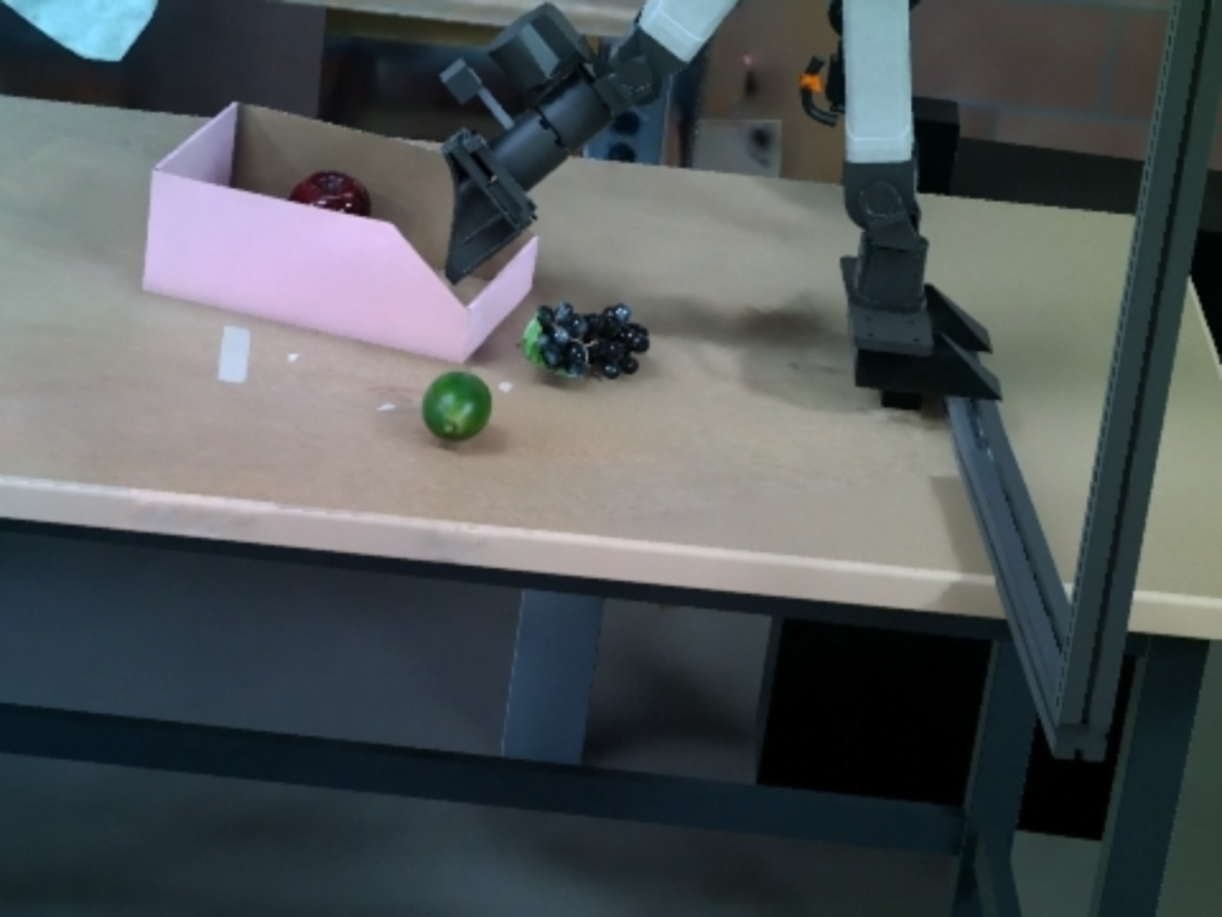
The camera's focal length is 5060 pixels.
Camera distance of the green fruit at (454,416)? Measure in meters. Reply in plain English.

The depth of the green fruit at (454,416) is 4.28 m.

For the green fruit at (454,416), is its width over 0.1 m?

No.

